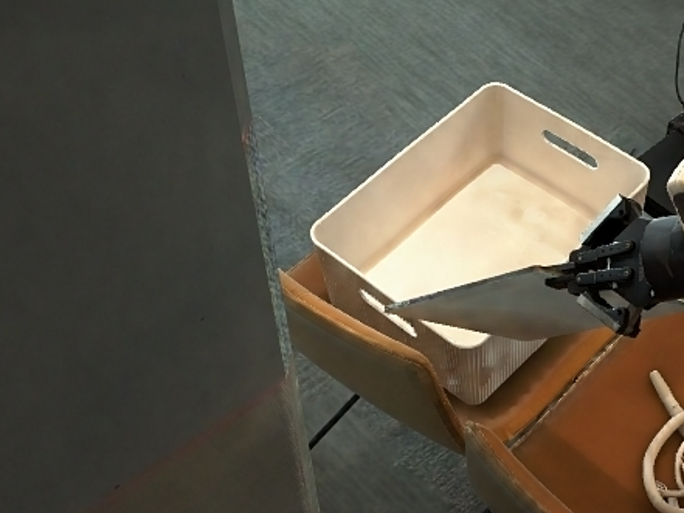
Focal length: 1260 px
Measured from the camera, the point at (666, 355) is 1.6 m away.
The distance between the lens and the white board lid at pixel (537, 307) is 1.3 m.
As the crow flies, the point at (607, 498) to the white board lid at pixel (537, 307) is 0.4 m.
From the lens, the point at (630, 321) is about 1.1 m away.
